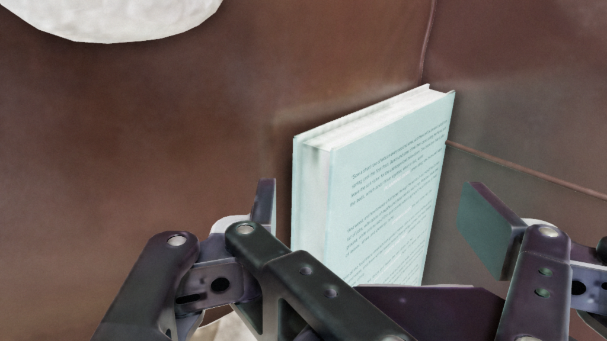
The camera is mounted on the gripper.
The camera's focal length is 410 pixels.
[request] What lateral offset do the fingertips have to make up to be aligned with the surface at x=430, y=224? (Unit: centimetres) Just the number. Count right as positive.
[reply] 8.3
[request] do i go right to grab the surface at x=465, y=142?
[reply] yes
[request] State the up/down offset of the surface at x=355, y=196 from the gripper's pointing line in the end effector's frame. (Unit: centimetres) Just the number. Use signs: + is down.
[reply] 2.1
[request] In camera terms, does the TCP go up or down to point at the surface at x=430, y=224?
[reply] down
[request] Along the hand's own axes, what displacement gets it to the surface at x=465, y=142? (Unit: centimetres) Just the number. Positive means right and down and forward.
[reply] (9.5, 2.2, 12.4)
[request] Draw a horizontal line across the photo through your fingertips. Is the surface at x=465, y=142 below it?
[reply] no
